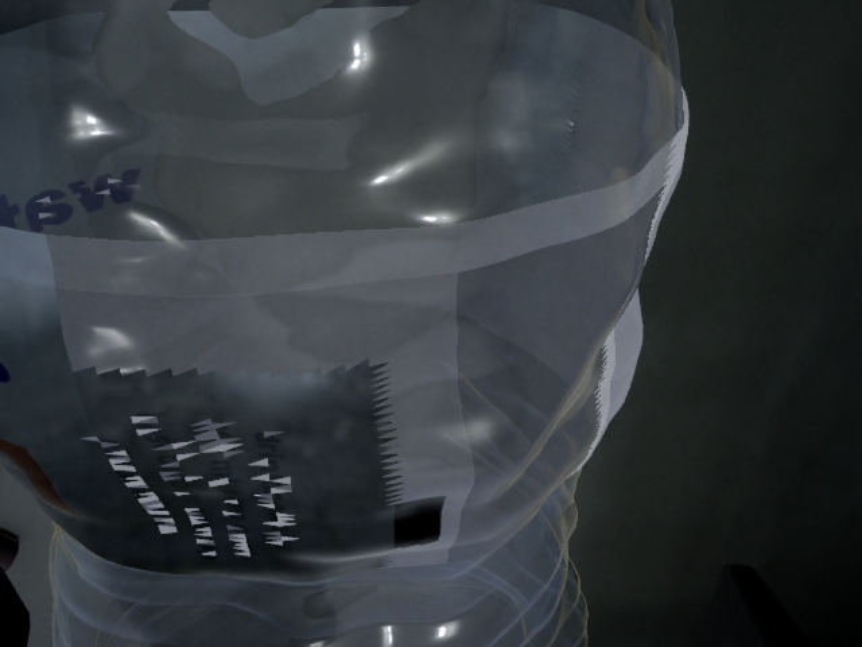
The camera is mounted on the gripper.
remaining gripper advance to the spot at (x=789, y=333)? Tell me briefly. 5.1 centimetres.
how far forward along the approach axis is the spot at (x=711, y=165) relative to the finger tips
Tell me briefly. Approx. 5.1 centimetres.
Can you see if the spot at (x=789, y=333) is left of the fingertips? no
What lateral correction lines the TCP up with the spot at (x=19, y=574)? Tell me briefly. For the spot at (x=19, y=574): 8.3 centimetres left.
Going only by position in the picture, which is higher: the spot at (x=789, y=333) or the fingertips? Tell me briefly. The spot at (x=789, y=333) is higher in the picture.
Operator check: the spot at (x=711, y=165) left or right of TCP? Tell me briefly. Should be right.
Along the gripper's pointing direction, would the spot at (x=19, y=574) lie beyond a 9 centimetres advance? no
